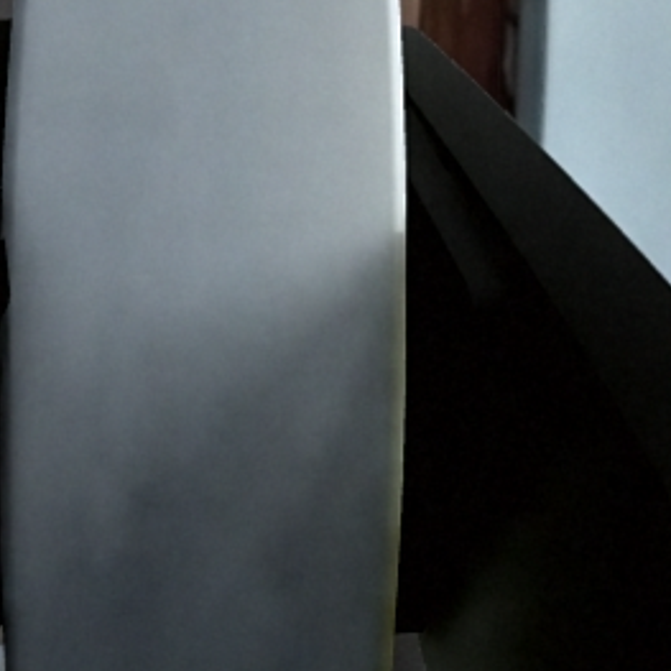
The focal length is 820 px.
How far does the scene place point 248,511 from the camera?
0.041 metres

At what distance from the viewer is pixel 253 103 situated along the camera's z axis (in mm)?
42

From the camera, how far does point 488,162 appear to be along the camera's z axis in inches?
1.89

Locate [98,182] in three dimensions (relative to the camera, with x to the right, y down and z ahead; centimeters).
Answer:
(-1.2, -0.8, 4.0)

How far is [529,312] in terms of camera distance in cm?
3.7

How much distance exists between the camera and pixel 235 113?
42 mm

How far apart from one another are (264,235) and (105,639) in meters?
0.023

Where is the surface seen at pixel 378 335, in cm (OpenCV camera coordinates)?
(0.2, 0.0, 4.3)

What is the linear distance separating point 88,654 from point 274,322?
2.0 centimetres

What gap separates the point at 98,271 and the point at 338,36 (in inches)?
0.72

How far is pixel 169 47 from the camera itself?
41 millimetres

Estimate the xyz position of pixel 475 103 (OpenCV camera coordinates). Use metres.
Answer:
(0.010, -0.016, 0.057)

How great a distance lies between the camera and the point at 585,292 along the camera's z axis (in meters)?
0.037

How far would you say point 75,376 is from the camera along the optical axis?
0.040 meters

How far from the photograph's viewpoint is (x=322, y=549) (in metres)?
0.042
